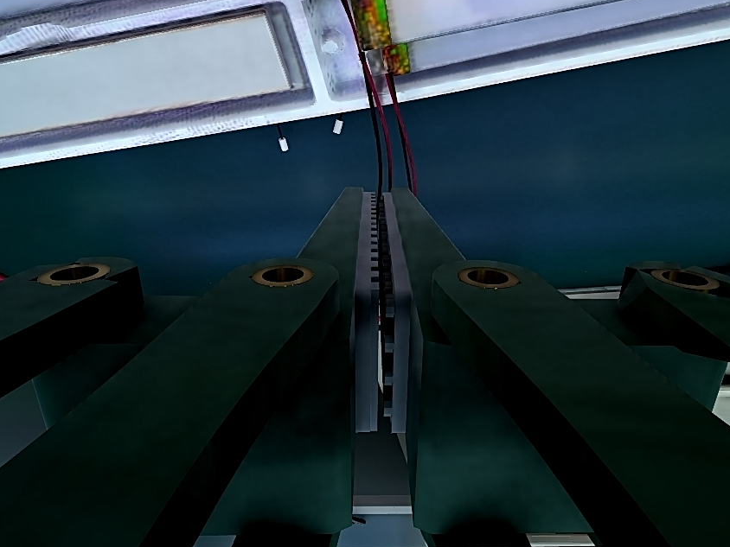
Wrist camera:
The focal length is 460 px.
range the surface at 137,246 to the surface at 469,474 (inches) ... 9.4
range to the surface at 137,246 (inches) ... 9.7
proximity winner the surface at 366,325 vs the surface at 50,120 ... surface at 366,325
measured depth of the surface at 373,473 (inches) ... 22.1
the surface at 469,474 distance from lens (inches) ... 1.9
